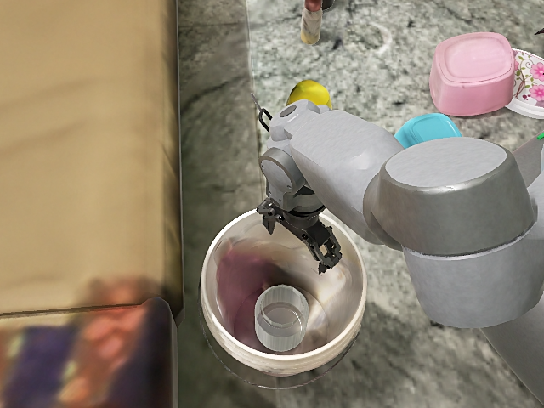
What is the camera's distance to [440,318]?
1.630ft

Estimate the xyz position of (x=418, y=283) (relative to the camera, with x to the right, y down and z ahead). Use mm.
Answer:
(101, 55, 498)

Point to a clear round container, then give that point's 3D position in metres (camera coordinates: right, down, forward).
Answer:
[281, 332], at (0.016, 0.214, 1.205)

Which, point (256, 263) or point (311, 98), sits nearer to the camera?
point (256, 263)

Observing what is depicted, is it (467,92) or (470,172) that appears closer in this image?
(470,172)

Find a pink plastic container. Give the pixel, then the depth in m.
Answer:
(476, 62), 1.462 m

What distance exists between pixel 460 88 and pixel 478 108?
3.15 inches

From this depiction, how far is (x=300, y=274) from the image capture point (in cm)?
131.1

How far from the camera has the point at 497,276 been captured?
1.527 feet

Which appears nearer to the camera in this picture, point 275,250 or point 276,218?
point 276,218

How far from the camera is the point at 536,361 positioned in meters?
1.121

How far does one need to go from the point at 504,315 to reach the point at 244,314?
885 millimetres

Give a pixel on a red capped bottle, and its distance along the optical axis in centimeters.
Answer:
(308, 37), 159.5 centimeters

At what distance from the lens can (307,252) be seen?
1.243m

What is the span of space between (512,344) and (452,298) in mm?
750

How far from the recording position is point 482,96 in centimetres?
147.0

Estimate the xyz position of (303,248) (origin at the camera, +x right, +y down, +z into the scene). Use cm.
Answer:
(5.4, 7.6, 123.6)

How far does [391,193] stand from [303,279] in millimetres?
840

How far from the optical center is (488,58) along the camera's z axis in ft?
4.796

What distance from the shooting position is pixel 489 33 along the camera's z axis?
1.483 m
